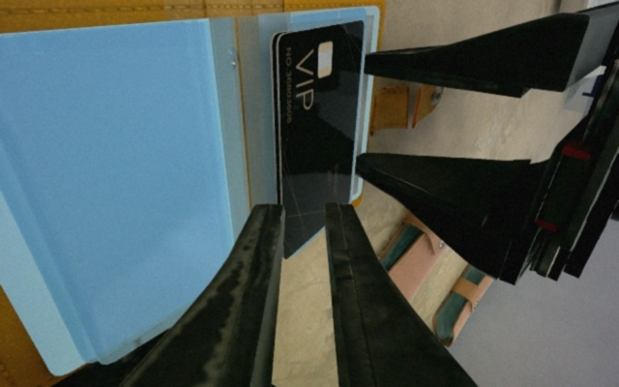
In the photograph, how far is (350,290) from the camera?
0.245ft

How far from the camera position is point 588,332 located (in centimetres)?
57.0

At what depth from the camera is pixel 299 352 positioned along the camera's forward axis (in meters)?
0.229

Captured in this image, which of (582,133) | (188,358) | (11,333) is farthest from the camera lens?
(582,133)

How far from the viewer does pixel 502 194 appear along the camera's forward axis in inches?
6.31

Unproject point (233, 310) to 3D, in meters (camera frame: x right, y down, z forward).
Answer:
(-0.014, 0.022, 0.070)

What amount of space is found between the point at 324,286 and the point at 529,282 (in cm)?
56.9

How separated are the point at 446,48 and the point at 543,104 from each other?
1.313 ft

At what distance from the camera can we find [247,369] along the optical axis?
0.196 feet

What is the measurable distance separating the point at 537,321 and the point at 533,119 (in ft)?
1.153

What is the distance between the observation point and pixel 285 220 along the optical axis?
0.462 feet

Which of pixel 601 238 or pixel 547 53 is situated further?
pixel 601 238

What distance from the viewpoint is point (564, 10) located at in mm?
340

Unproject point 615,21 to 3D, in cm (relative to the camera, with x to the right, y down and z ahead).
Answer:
(10.9, -6.1, 13.1)

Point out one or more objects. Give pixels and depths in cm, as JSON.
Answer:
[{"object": "black card", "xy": [305, 105], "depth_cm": 12.8}]

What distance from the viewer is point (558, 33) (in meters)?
0.107

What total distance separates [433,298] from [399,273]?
0.196 metres
